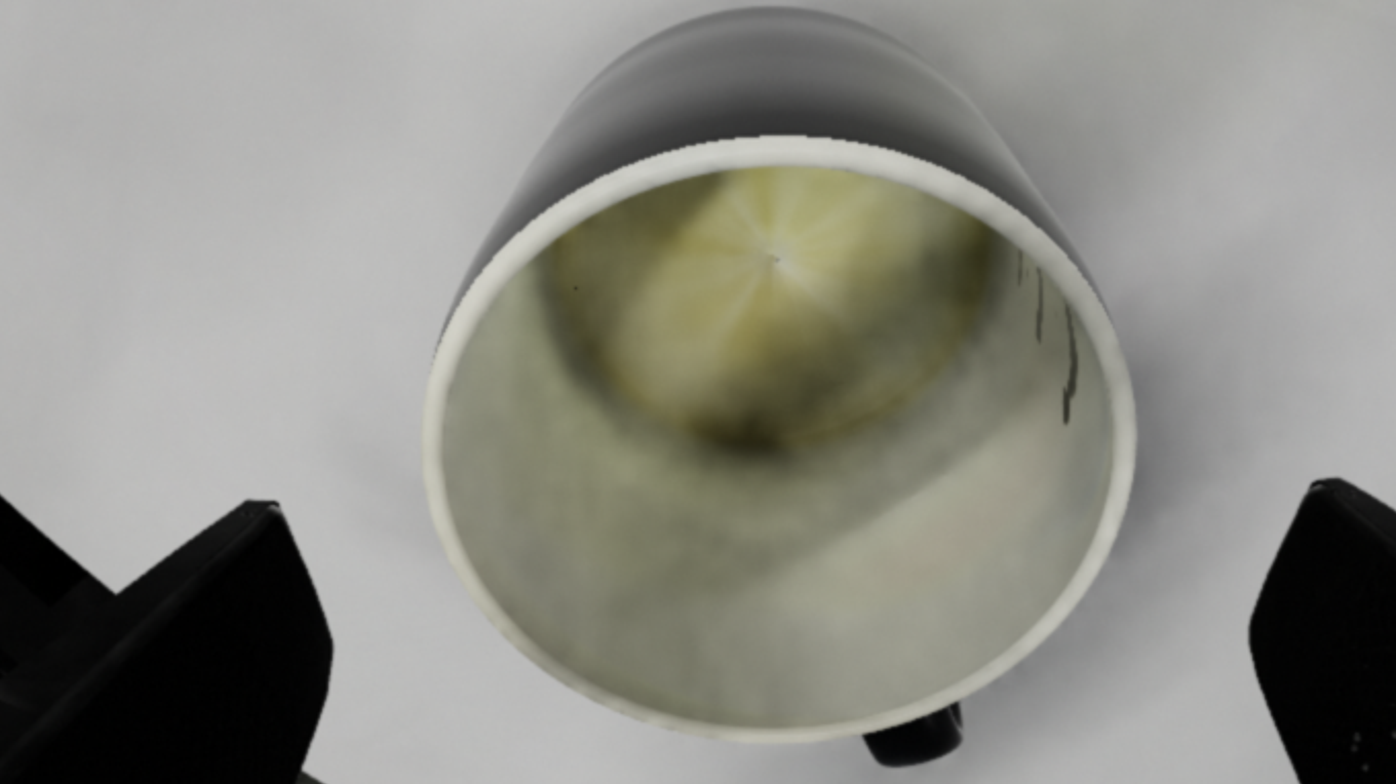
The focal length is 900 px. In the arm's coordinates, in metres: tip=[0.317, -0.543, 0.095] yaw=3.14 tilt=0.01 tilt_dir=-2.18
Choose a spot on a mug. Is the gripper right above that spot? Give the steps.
Mug: pixel (672, 364)
Going straight down, the gripper lands at: (773, 241)
Gap right in the picture ≈ -0.021 m
Gap up in the picture ≈ -0.026 m
Picture right, in the arm's axes = (cos(yaw), sin(yaw)) = (cos(3.14), sin(3.14)) = (-1.000, 0.002)
Picture up, in the arm's axes = (-sin(yaw), cos(yaw)) = (-0.002, -1.000)
Move = gap right × picture right + gap up × picture up = -0.021 × (-1.000, 0.002) + (-0.026) × (-0.002, -1.000) = (0.021, 0.026) m
Goal = tip + move = (0.317, -0.543) + (0.021, 0.026) = (0.338, -0.517) m
Distance to move = √(0.021² + 0.026²) = 0.033 m
Lined up (within 0.02 m)? 0.033 ≥ 0.02, so no
